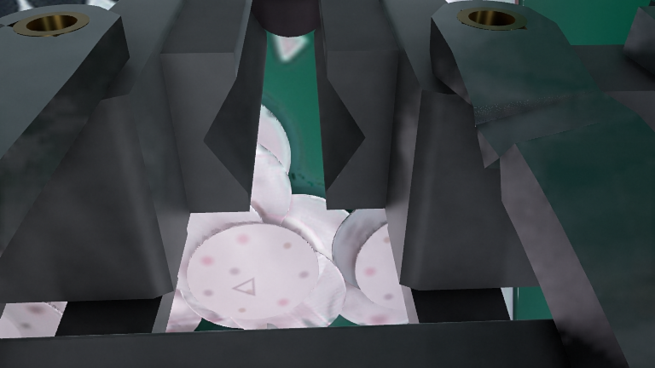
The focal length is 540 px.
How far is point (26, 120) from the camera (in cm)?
3.2
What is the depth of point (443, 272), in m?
0.058
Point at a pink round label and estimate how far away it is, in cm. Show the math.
Position in the image: (261, 271)
Opposite edges: (186, 271), (318, 271)
Span in the image = 318 - 186 = 132 px
Actual span: about 5.0 cm
Distance from the camera = focal length * actual span / span in the image = 540 * 5.0 / 132 = 20.5 cm
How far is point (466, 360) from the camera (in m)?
0.024
